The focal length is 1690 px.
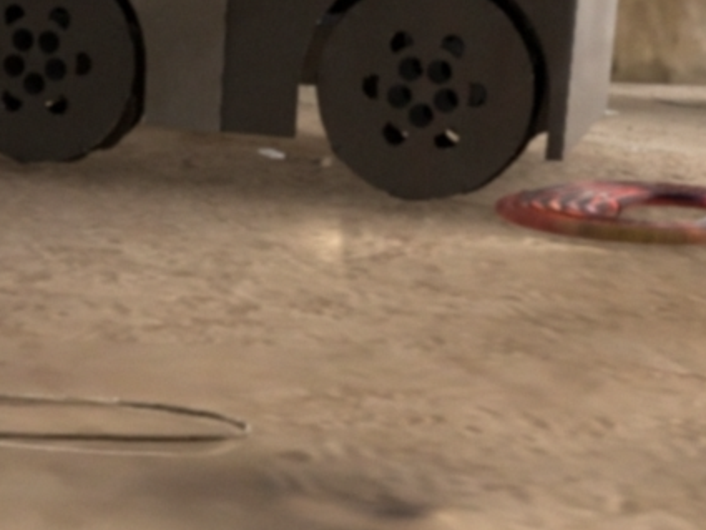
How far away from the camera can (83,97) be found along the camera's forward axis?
4.732 feet

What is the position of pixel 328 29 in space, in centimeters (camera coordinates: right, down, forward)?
(-2.9, -26.9, 193.4)

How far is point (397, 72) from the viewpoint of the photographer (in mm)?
1382

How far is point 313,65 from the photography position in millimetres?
1944

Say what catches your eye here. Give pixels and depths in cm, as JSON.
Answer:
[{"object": "red copper wire coil", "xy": [580, 206], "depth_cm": 140.8}]

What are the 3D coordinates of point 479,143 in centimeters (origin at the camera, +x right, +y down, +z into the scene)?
(10.1, -9.8, 137.8)

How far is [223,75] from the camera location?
141.0 centimetres

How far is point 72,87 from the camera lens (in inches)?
56.81

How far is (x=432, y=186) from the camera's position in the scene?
1.39 metres

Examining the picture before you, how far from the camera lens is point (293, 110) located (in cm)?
140.2

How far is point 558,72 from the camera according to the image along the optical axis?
1.35 metres
